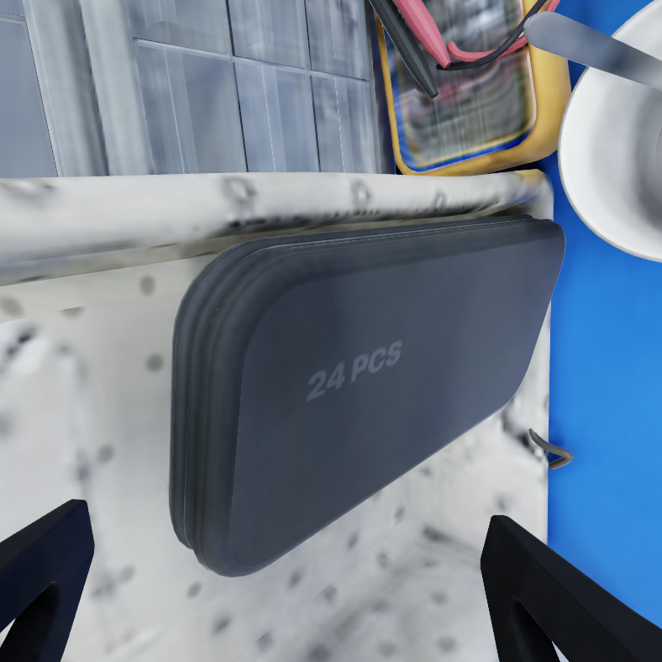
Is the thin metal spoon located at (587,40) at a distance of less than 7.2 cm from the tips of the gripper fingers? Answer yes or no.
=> No.
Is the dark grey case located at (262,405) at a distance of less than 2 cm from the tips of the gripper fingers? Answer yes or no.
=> No.
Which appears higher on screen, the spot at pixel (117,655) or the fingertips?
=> The fingertips.
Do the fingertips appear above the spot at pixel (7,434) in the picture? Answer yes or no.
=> No.
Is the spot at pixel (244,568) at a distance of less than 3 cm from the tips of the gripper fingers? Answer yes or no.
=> No.
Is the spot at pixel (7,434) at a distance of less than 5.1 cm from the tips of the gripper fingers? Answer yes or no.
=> No.
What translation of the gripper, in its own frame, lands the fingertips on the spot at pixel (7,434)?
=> Left by 9.3 cm, down by 1.8 cm, forward by 5.7 cm.
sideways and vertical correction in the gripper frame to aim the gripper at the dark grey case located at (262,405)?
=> Left by 0.8 cm, up by 1.1 cm.
